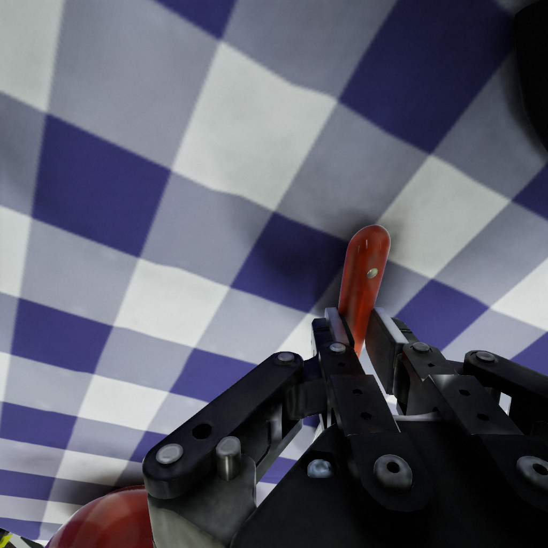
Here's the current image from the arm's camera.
Which of the surface at (x=308, y=118) or the surface at (x=426, y=535) is the shorter distance from the camera? Tell me briefly.
Answer:
Looks like the surface at (x=426, y=535).
dist the surface at (x=426, y=535) to the red handled spoon seen at (x=356, y=275), in cm? A rough figure will do. Tell me briefly.
Answer:
Somewhere around 9 centimetres.
Distance of the red handled spoon seen at (x=356, y=275) from the lens, in cm? A rough figure will do. Answer in a sentence.
Answer:
I'd estimate 14 centimetres.
